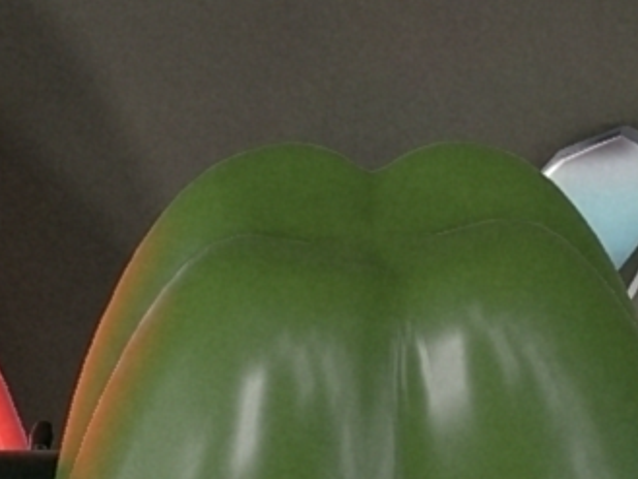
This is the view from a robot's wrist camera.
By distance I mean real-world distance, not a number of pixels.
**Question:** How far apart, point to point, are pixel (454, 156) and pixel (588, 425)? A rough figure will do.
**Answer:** The distance of pixel (454, 156) from pixel (588, 425) is about 2 cm.

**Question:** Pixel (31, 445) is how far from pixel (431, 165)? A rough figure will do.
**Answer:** A string stretched from pixel (431, 165) to pixel (31, 445) would measure 3 cm.

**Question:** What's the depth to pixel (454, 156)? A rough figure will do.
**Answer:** The depth of pixel (454, 156) is 9 cm.

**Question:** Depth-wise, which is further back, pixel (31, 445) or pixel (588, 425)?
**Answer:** Out of pixel (31, 445) and pixel (588, 425), the one further from the camera is pixel (31, 445).

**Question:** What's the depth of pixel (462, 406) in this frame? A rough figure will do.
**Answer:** In this image, the depth of pixel (462, 406) is roughly 8 cm.

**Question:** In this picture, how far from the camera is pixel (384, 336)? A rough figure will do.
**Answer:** The picture puts pixel (384, 336) at a depth of 8 cm.

